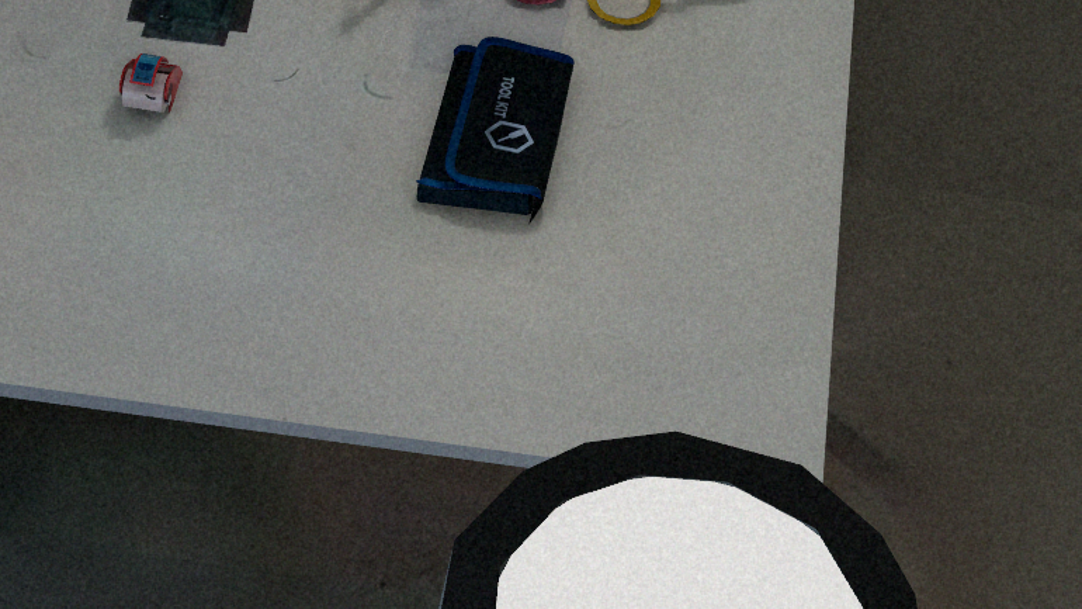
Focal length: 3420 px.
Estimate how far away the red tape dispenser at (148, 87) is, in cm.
410.4
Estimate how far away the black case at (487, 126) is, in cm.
417.7
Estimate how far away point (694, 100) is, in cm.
415.7
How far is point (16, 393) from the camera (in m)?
3.84
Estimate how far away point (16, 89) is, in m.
4.15
